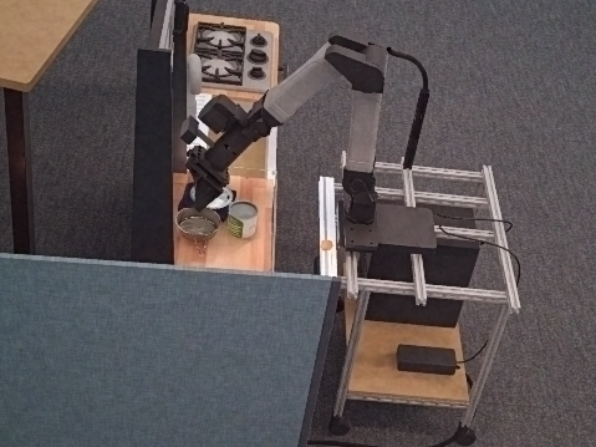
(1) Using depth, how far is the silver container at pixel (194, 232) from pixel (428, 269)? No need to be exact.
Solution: 0.6 m
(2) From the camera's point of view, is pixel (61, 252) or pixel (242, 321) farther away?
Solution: pixel (61, 252)
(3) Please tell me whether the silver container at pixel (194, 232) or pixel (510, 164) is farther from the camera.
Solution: pixel (510, 164)
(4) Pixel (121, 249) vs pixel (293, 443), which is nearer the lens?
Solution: pixel (293, 443)
